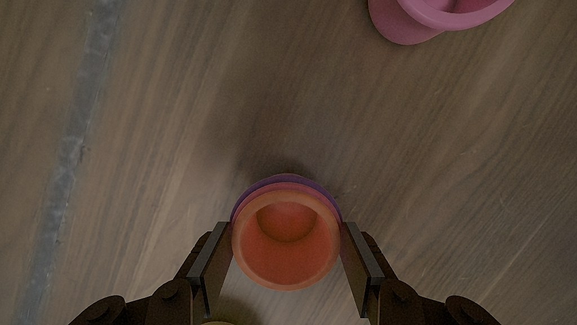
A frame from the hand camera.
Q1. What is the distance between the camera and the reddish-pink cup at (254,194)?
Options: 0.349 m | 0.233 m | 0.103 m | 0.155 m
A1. 0.103 m

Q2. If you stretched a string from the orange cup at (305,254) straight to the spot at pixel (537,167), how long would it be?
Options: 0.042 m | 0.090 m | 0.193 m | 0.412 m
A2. 0.193 m

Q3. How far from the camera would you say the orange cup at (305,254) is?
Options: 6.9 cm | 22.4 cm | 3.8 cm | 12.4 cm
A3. 12.4 cm

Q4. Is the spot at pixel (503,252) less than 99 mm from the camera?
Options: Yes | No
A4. No

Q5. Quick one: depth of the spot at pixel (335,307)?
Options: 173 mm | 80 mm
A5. 173 mm

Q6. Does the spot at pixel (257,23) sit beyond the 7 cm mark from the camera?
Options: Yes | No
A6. Yes

